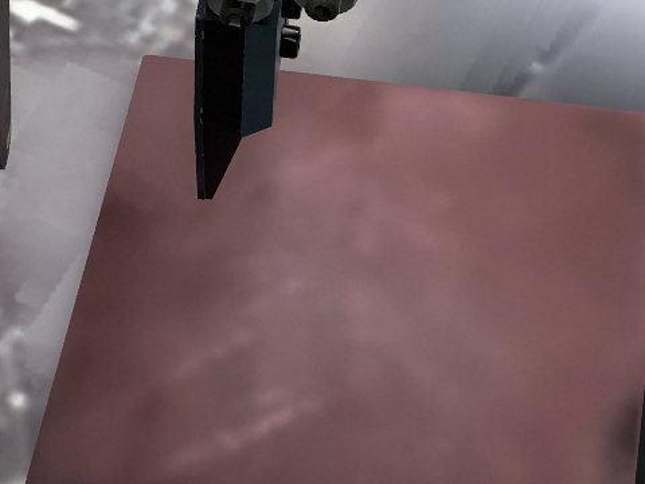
* **range to the point at (296, 292):** 508 millimeters
* **depth to the point at (58, 377):** 496 millimeters
* **the point at (630, 30) observed depth:** 547 millimeters
